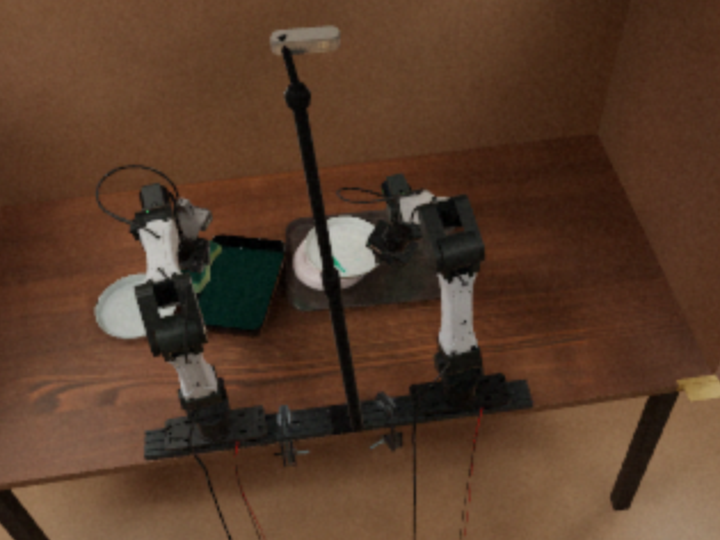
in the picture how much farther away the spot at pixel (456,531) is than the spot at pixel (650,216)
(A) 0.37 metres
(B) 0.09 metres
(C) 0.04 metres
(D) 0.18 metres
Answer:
(A) 0.37 metres
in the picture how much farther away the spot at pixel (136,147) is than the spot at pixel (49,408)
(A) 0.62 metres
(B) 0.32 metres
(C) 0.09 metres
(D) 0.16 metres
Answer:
(B) 0.32 metres
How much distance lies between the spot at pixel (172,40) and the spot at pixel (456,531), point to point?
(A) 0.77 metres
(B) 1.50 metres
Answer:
(B) 1.50 metres
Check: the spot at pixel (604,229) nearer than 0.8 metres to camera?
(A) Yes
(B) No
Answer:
(B) No
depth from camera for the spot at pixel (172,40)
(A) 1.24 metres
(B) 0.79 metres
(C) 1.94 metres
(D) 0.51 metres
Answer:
(C) 1.94 metres
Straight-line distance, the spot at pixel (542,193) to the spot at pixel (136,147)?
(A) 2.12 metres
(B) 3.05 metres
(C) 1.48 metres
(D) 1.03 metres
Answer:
(D) 1.03 metres
